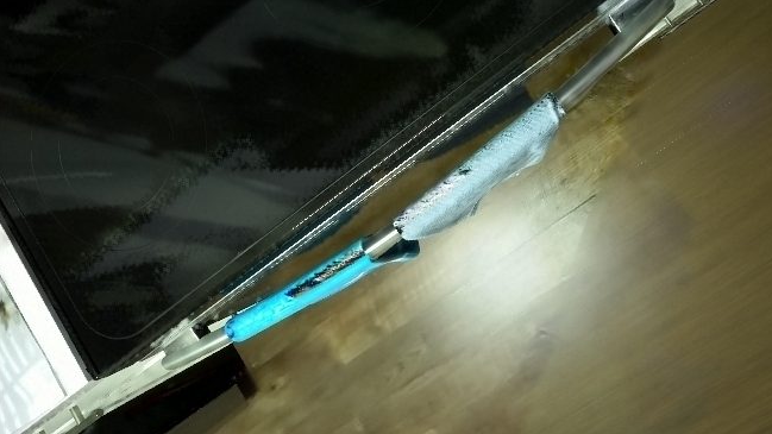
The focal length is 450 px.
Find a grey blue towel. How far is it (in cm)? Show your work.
Location: (537, 138)
Endpoints: (405, 238), (564, 109)
Size in pixels = sqrt((564 - 405)^2 + (238 - 109)^2) = 205 px
Actual size ≈ 21.9 cm
Distance from the camera = focal length * actual size / size in pixels = 450 * 21.9 / 205 = 48.1 cm
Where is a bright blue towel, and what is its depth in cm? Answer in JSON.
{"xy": [267, 310], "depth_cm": 51.7}
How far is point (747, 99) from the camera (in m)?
1.19
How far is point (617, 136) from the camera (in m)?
1.25
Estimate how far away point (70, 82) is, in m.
0.50
